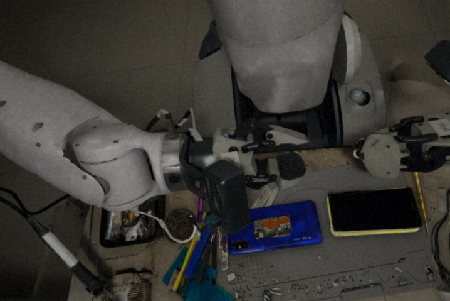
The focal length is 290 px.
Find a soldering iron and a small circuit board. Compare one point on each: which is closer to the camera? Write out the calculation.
Soldering iron: pixel (98, 288), depth ≈ 41.5 cm
Small circuit board: pixel (281, 223), depth ≈ 51.2 cm
Comparison: 41.5 < 51.2
Answer: soldering iron
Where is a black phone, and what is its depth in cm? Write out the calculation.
Location: (397, 210)
Edge pixels: (330, 212), (418, 207)
Size in pixels = sqrt((418 - 330)^2 + (212 - 207)^2) = 88 px
Real size ≈ 14.2 cm
Depth = focal length * real size / size in pixels = 290 * 14.2 / 88 = 46.8 cm
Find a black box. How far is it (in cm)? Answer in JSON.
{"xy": [157, 229], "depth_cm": 50.7}
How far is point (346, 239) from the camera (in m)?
0.500
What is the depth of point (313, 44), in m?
0.453
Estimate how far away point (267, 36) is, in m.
0.435
